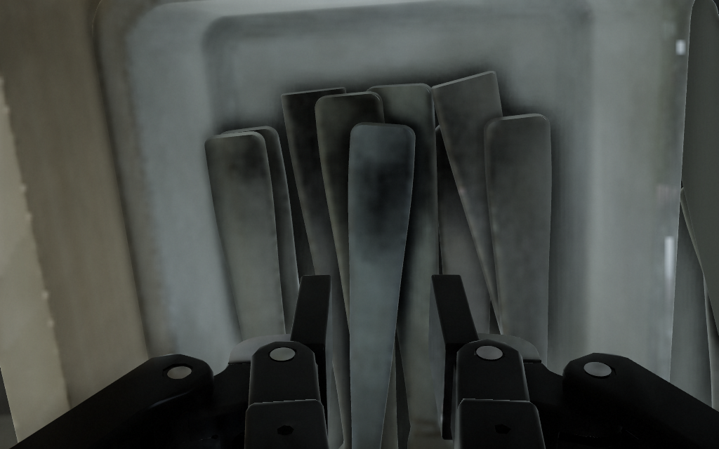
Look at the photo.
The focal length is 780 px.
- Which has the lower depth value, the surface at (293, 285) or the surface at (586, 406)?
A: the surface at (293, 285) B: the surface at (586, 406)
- B
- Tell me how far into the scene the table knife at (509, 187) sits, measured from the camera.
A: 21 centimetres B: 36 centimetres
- A
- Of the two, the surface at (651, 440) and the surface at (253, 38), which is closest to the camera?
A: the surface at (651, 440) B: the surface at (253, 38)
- A
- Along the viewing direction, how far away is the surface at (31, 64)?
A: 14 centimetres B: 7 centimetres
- A
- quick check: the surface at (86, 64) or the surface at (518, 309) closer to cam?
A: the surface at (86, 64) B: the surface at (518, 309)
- A
